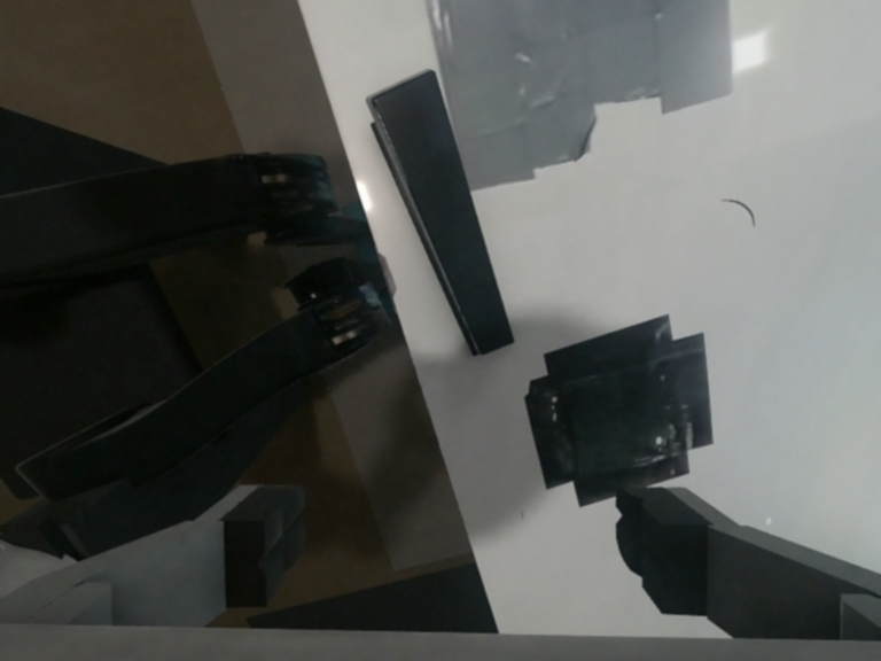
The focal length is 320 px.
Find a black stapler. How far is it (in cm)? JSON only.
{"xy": [483, 318], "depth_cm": 19.8}
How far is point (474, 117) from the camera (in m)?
0.208
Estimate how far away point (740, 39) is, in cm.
20.5
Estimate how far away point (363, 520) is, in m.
1.159
